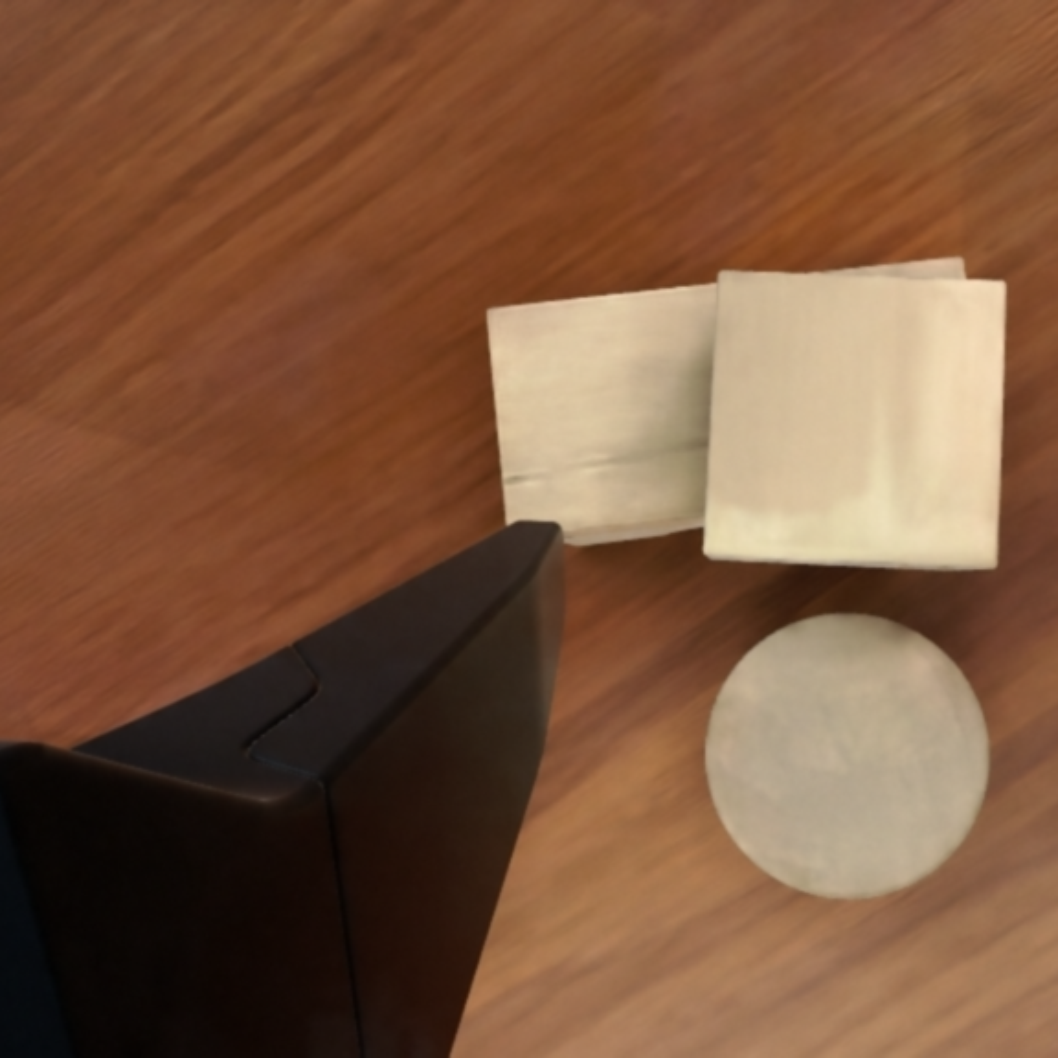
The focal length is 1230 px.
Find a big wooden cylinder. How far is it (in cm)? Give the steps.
Pixel: (853, 783)
Edges: (705, 755), (990, 755)
Apparent span = 990 - 705 = 285 px
Physical span ~ 3.1 cm
Depth = focal length * physical span / apparent span = 1230 * 3.1 / 285 = 13.4 cm
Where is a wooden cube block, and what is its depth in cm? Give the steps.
Pixel: (847, 445)
Edges: (711, 415), (1002, 426)
Apparent span = sqrt((1002 - 711)**2 + (426 - 415)**2) = 291 px
Physical span ~ 2.9 cm
Depth = focal length * physical span / apparent span = 1230 * 2.9 / 291 = 12.3 cm
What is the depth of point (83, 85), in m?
0.205
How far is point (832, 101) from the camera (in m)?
0.199
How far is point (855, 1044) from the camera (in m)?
0.192
